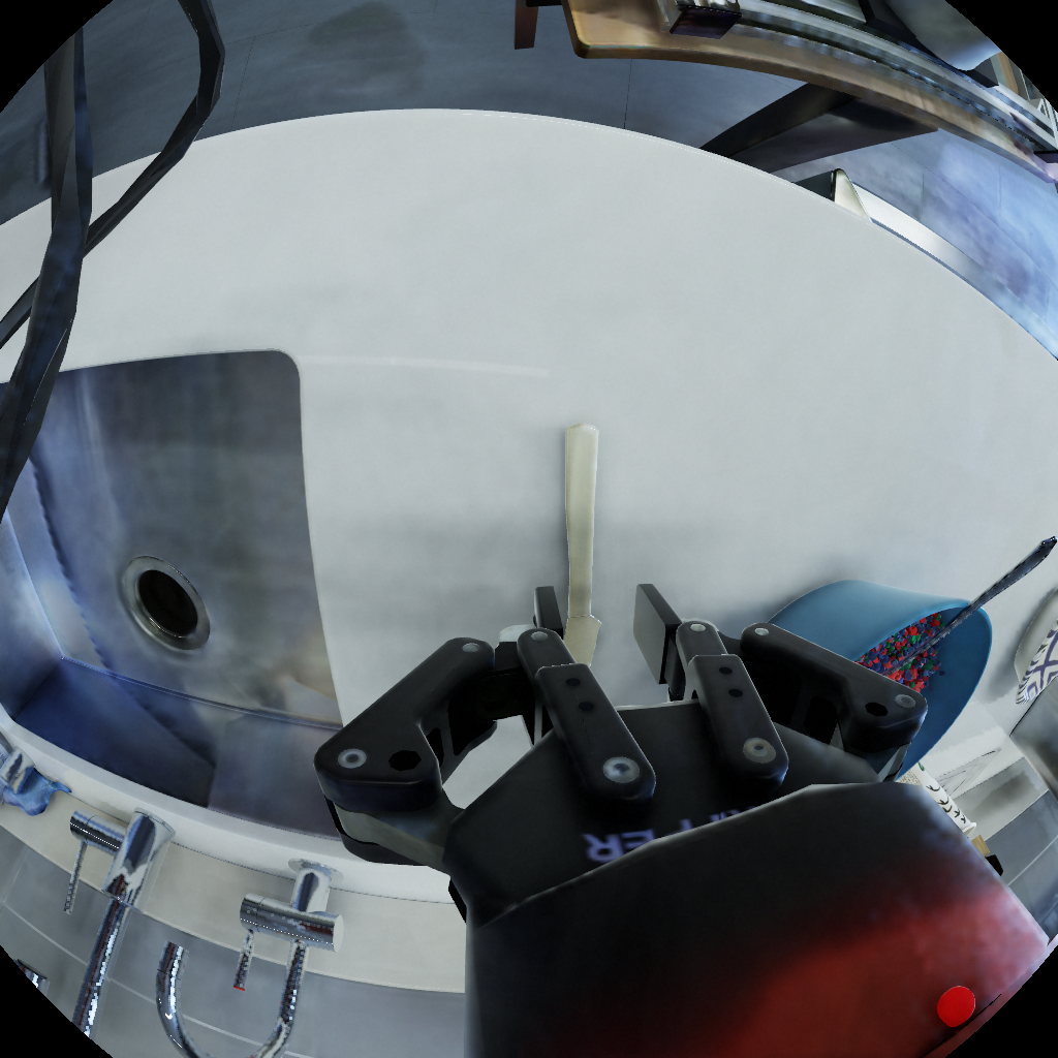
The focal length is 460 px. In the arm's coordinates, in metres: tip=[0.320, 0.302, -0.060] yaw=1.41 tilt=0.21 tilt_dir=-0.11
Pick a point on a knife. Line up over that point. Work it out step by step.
Knife: at (584, 648)
Where the gripper would land: (584, 582)
Offset right in the picture ≈ 0.003 m
Offset up in the picture ≈ -0.036 m
Picture right, in the arm's axes = (cos(yaw), sin(yaw)) = (cos(1.41), sin(1.41)) = (0.160, 0.987)
Picture up, in the arm's axes = (-sin(yaw), cos(yaw)) = (-0.987, 0.160)
Move = offset right * picture right + offset up * picture up = 0.003 * (0.160, 0.987) + (-0.036) * (-0.987, 0.160) = (0.036, -0.003) m
New position = tip + move = (0.320, 0.302) + (0.036, -0.003) = (0.356, 0.299) m
Distance to move = sqrt(0.036^2 + (-0.003)^2) = 0.036 m
Lined up to begin with (within 0.02 m)? 0.036 >= 0.02, so no
